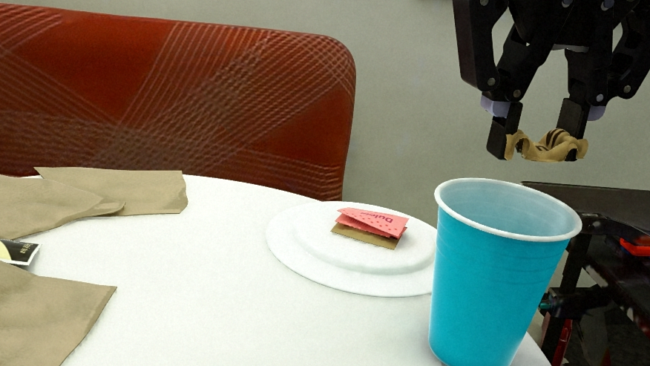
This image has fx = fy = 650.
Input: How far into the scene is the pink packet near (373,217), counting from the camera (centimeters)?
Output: The pink packet near (373,217) sits about 60.7 centimeters away.
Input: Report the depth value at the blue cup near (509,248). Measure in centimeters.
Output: That's 40.1 centimeters.
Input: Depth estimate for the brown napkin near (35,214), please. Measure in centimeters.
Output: Approximately 57.8 centimeters.
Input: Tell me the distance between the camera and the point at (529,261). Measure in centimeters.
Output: Somewhere near 40.6 centimeters.
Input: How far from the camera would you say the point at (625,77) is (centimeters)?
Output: The point at (625,77) sits about 40.7 centimeters away.
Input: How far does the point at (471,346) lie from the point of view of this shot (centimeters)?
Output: Looks like 44.1 centimeters.
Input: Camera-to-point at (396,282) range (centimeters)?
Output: Roughly 55.2 centimeters from the viewpoint.
